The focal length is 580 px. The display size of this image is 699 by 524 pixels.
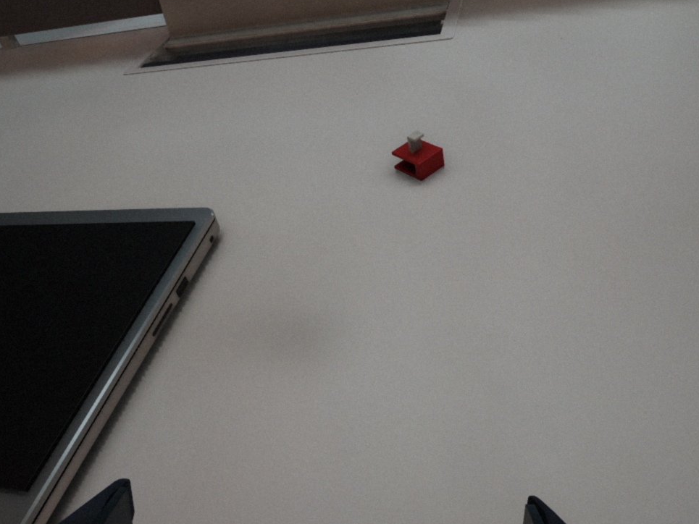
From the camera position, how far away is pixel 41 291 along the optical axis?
0.36m

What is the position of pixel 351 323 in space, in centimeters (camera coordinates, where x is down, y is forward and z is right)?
(3.4, 32.3, 0.1)

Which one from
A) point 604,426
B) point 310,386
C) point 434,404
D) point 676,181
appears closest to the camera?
point 604,426

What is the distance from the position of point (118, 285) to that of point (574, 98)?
0.36 meters

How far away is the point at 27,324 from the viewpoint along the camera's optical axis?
1.119ft

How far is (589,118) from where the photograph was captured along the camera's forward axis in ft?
1.39

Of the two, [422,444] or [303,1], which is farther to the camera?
[303,1]

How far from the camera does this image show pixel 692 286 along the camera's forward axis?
0.957 feet

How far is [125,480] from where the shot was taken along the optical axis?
104mm

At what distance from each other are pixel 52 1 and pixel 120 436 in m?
0.75

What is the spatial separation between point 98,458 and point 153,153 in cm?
31.4

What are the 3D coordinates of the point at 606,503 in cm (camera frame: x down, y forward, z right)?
(9.4, 22.5, 10.0)

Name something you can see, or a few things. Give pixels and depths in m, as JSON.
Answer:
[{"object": "red clip", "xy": [428, 161], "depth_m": 0.402}]

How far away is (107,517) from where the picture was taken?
0.09 metres

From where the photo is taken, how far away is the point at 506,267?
329 millimetres

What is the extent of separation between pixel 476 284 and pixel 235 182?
0.23 meters

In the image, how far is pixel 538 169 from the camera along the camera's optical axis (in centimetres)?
39.0

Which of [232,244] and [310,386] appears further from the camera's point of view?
[232,244]
